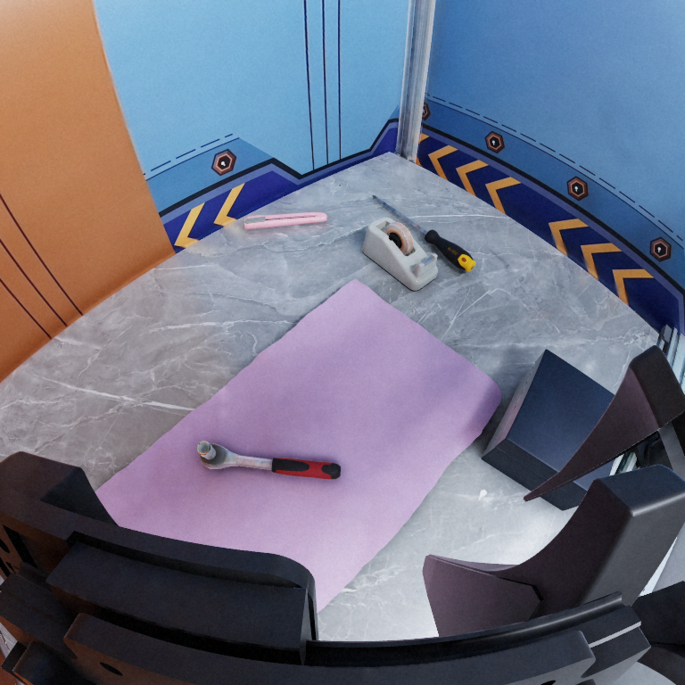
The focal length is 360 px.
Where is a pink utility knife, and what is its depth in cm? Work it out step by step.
Location: (287, 218)
Edges: (244, 223), (326, 216)
Apparent size = √((326 - 244)² + (223 - 216)²) = 82 px
Physical size ≈ 14.1 cm
Distance = focal length × physical size / apparent size = 360 × 14.1 / 82 = 61.9 cm
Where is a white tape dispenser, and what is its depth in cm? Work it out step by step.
Location: (416, 274)
Edges: (367, 227), (434, 279)
Apparent size = √((434 - 367)² + (279 - 227)²) = 85 px
Physical size ≈ 12.5 cm
Distance = focal length × physical size / apparent size = 360 × 12.5 / 85 = 52.9 cm
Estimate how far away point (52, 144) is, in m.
0.303
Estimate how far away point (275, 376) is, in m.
0.419
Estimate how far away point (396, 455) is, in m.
0.371
